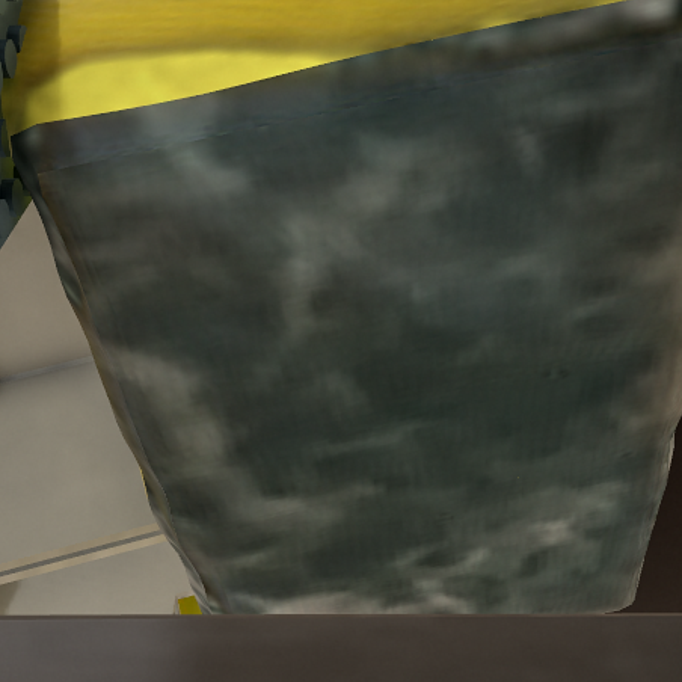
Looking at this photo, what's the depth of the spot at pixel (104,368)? 115 millimeters
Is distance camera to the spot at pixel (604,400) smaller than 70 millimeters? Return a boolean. false
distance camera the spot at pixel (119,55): 96 millimeters
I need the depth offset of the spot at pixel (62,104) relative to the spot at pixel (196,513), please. -40 millimeters
